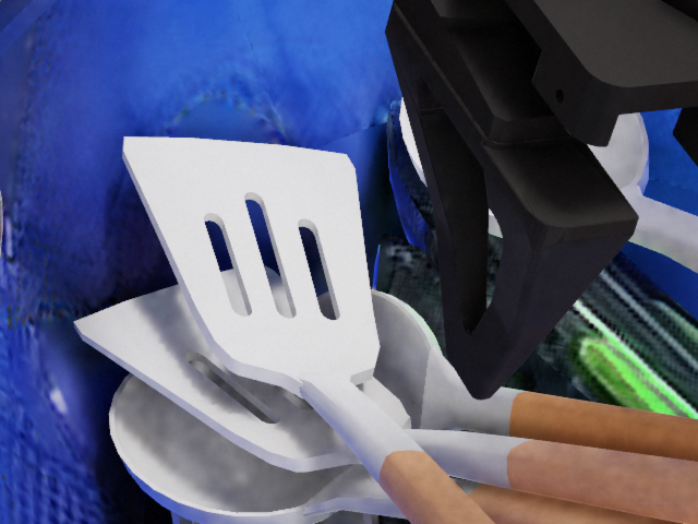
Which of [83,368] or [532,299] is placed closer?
[532,299]

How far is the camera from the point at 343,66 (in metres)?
0.714

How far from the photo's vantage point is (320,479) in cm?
66.3

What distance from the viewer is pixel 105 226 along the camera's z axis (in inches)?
27.02

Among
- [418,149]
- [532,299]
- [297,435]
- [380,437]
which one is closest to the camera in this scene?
[532,299]

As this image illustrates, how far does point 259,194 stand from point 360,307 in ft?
0.145

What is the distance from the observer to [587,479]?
57.7 centimetres

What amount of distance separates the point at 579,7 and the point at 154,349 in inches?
10.68

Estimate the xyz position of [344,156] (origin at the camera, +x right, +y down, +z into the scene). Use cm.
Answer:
(-0.1, -3.1, 70.3)

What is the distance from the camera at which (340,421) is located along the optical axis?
611mm

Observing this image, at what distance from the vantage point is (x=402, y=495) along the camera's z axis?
57.9cm

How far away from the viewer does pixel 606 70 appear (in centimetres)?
40.2

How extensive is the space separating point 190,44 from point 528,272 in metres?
0.277

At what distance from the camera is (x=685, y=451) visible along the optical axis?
22.68 inches

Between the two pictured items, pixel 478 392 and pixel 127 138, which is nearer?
pixel 478 392

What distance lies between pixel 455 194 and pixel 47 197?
8.74 inches

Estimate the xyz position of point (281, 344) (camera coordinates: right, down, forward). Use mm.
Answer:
(-18, 22, 645)

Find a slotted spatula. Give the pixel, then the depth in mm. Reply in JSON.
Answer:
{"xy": [194, 191], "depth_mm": 669}
